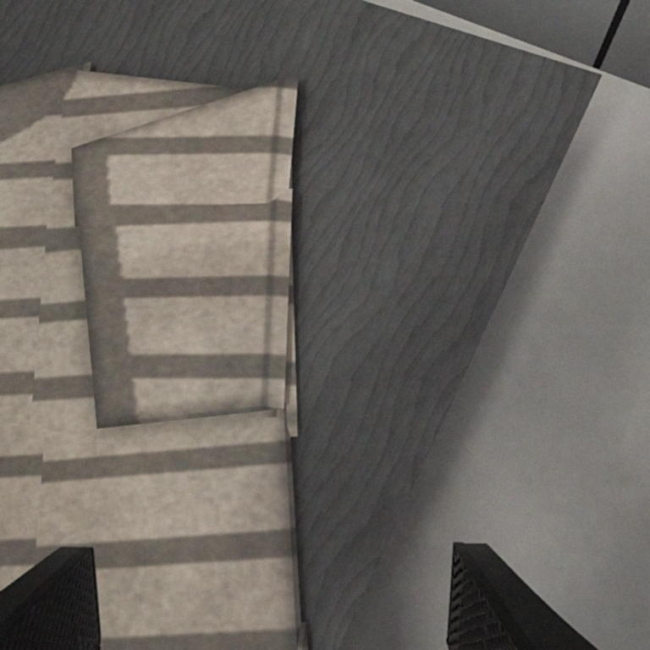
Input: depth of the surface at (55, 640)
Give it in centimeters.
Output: 9.4 cm
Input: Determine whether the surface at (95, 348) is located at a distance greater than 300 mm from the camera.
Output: no
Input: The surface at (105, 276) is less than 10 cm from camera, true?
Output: no
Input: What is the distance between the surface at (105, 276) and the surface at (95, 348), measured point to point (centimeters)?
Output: 2.4 cm
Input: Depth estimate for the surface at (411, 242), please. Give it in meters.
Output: 0.198 m
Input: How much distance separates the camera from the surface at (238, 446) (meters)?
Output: 0.185 m
